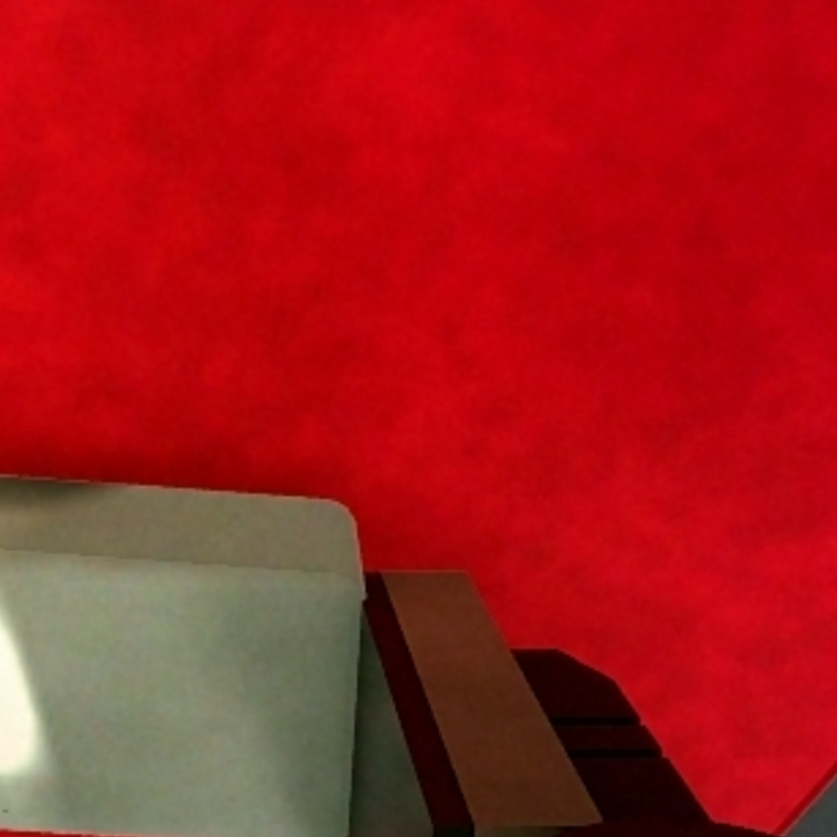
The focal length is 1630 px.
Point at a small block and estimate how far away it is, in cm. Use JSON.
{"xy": [110, 601], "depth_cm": 8.8}
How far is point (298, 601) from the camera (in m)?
0.09
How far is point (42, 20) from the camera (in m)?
0.09
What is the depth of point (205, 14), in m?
0.09
